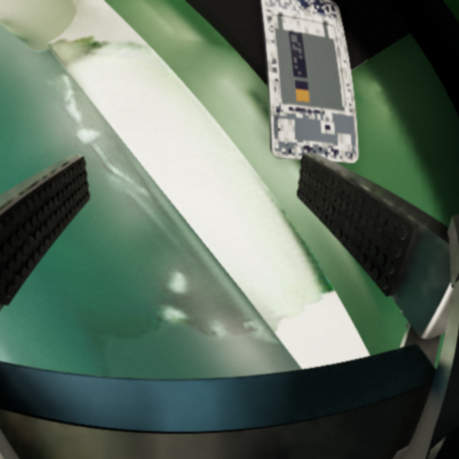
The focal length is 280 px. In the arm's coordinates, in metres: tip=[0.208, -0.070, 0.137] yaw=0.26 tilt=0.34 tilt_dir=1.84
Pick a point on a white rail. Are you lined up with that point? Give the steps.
White rail: at (257, 261)
Where the gripper would land: (192, 173)
Gap right in the picture ~ 0.045 m
Gap up in the picture ~ -0.062 m
Picture right, in the arm's axes = (cos(yaw), sin(yaw)) = (cos(0.26), sin(0.26)) = (0.966, 0.257)
Picture up, in the arm's axes = (-sin(yaw), cos(yaw)) = (-0.257, 0.966)
Move = gap right * picture right + gap up * picture up = 0.045 * (0.966, 0.257) + (-0.062) * (-0.257, 0.966) = (0.059, -0.048) m
New position = tip + move = (0.208, -0.070) + (0.059, -0.048) = (0.267, -0.118) m
Distance to move = sqrt(0.059**2 + (-0.048)**2) = 0.076 m
Lined up (within 0.02 m)? 0.076 >= 0.02, so no
